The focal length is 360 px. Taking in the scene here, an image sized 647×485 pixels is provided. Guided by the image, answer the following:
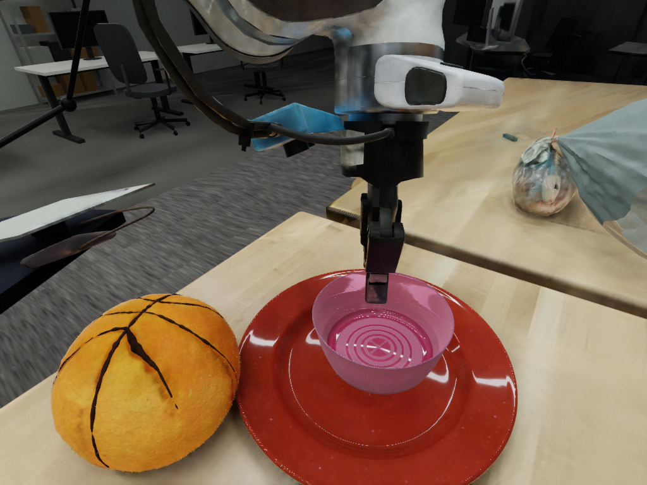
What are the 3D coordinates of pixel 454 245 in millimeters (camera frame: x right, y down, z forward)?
(198, 4, 543)

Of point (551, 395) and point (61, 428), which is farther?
point (551, 395)

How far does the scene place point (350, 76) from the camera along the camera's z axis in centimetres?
27.3

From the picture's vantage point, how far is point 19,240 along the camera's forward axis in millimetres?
722

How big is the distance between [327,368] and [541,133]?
944 mm

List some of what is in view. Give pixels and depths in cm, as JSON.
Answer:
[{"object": "orange ball", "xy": [169, 357], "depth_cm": 25.6}, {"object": "pink bowl", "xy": [349, 327], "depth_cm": 35.3}]

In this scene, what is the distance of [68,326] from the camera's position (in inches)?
67.45

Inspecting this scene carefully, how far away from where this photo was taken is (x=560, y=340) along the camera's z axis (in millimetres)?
386

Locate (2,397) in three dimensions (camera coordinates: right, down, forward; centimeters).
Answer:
(-126.2, 60.9, 141.2)

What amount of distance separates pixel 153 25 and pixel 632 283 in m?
0.575

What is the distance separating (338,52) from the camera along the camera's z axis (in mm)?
281

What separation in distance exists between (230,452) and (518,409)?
0.253 m

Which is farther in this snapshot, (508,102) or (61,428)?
(508,102)

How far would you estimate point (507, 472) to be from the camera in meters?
0.279

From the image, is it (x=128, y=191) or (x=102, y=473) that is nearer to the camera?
(x=102, y=473)

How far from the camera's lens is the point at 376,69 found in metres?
0.258

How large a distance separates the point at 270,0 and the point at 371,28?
0.247 feet

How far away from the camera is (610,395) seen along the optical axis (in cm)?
33.1
